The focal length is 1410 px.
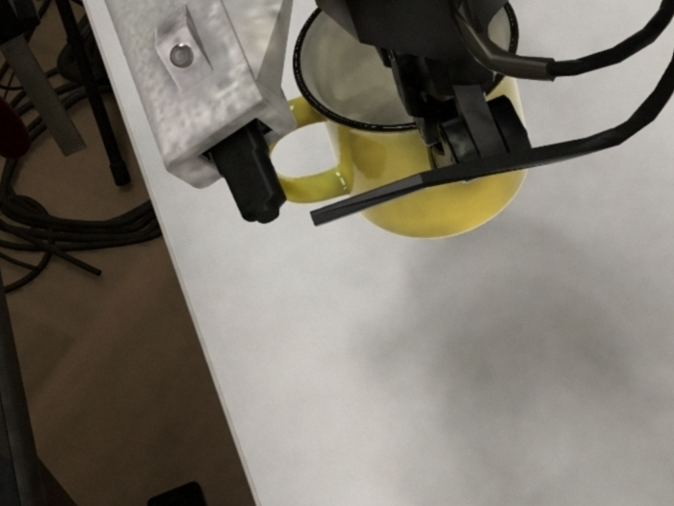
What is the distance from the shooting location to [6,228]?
1749mm

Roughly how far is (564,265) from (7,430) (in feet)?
0.921

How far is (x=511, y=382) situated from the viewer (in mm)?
674

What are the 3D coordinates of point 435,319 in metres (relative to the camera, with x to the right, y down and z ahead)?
(0.049, 0.033, 0.703)

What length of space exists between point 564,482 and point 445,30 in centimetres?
26.0

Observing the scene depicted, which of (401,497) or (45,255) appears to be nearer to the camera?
(401,497)

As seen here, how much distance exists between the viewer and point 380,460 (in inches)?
26.18

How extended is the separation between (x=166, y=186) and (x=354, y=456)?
208 mm

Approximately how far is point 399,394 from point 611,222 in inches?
5.59

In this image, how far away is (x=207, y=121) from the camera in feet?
1.324

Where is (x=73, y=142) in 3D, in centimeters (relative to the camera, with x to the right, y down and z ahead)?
(-18.1, -7.6, 98.2)

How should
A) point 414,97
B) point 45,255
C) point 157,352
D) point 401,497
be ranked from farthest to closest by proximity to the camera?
1. point 45,255
2. point 157,352
3. point 401,497
4. point 414,97

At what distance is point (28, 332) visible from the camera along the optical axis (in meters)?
1.669

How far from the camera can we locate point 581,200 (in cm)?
72.6

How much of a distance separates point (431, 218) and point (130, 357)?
3.421 feet

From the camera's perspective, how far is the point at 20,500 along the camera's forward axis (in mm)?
580

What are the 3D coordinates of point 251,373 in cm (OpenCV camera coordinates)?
(-4.2, 6.0, 70.8)

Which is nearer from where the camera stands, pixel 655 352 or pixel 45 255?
pixel 655 352

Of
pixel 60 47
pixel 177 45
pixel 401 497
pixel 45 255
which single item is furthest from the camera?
pixel 60 47

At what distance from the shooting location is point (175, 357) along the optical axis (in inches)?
63.27

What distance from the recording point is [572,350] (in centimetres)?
67.7

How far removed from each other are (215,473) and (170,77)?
113.4cm
